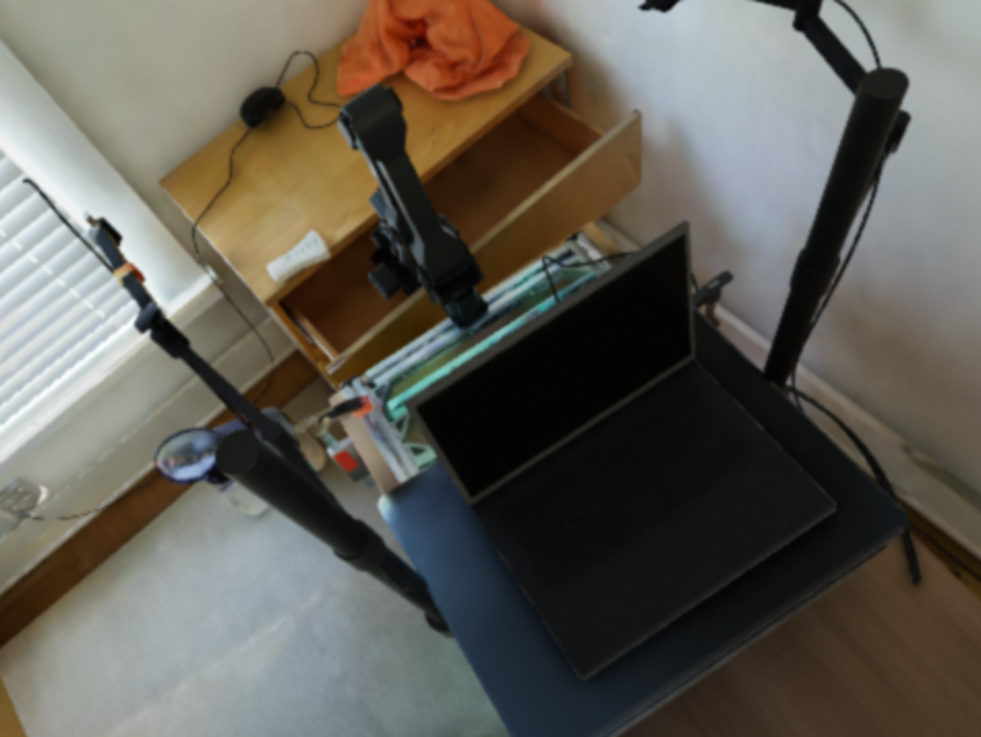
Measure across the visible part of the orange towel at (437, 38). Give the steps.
Physical size ≈ 38.3 cm
Edges: (354, 35), (529, 42)
Apparent size = √((529 − 354)² + (42 − 35)²) = 175 px
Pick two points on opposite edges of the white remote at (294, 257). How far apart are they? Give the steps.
Physical size ≈ 12.0 cm
Edges: (269, 271), (324, 242)
Apparent size = √((324 − 269)² + (271 − 242)²) = 62 px
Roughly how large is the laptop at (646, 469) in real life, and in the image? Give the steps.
Physical size ≈ 37.1 cm
Edges: (544, 311), (722, 586)
Apparent size = √((722 − 544)² + (586 − 311)²) = 328 px
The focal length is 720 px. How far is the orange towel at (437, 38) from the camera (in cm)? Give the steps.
Distance = focal length × physical size / apparent size = 720 × 38.3 / 175 = 157.6 cm
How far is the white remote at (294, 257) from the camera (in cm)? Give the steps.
Distance = focal length × physical size / apparent size = 720 × 12.0 / 62 = 139.4 cm
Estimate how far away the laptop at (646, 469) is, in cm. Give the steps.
Distance = focal length × physical size / apparent size = 720 × 37.1 / 328 = 81.4 cm
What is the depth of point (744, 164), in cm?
137.8
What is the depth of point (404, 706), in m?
1.726
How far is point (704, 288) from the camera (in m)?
1.099
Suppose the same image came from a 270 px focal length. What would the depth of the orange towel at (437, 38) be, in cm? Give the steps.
Distance = focal length × physical size / apparent size = 270 × 38.3 / 175 = 59.1 cm
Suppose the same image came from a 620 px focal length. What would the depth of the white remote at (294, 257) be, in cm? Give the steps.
Distance = focal length × physical size / apparent size = 620 × 12.0 / 62 = 120.0 cm
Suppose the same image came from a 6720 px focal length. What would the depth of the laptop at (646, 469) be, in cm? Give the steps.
Distance = focal length × physical size / apparent size = 6720 × 37.1 / 328 = 760.1 cm
